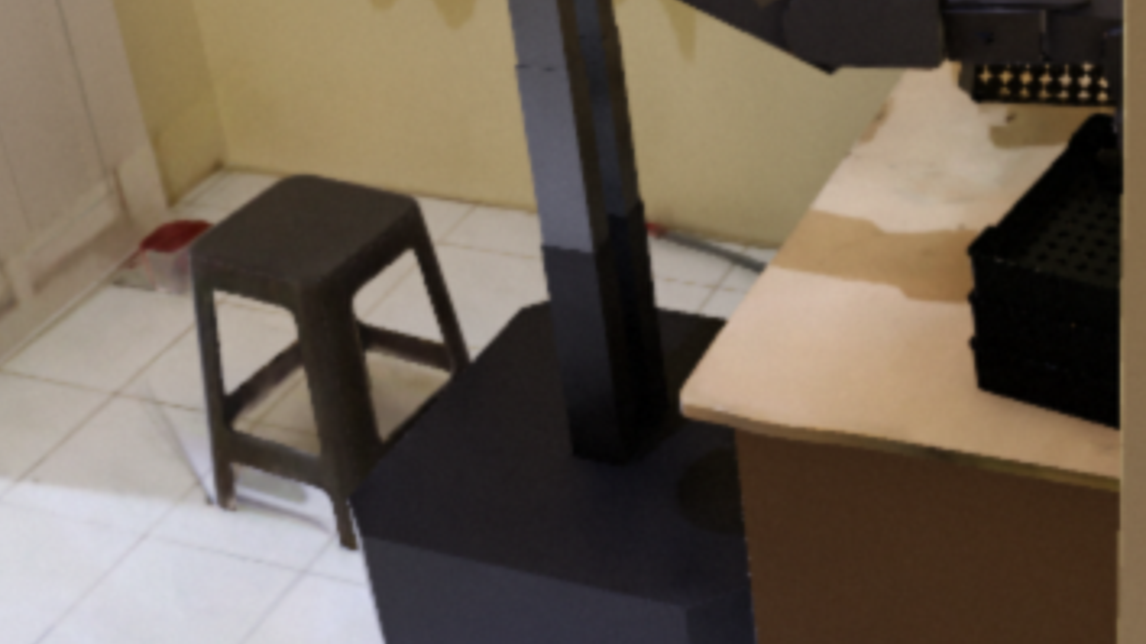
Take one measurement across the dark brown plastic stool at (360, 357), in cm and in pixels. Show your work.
Actual size ~ 39.8 cm
Edge pixels: (200, 376), (465, 346)
Size in the image = sqrt((465 - 200)**2 + (376 - 346)**2) = 267 px
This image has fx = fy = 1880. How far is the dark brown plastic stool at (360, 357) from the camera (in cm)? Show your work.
Depth = focal length * actual size / size in the image = 1880 * 39.8 / 267 = 280.2 cm
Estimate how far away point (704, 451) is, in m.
2.640
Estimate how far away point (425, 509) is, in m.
2.563
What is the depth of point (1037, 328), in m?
1.872
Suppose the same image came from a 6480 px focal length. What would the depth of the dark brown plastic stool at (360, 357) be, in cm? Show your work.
Depth = focal length * actual size / size in the image = 6480 * 39.8 / 267 = 965.9 cm
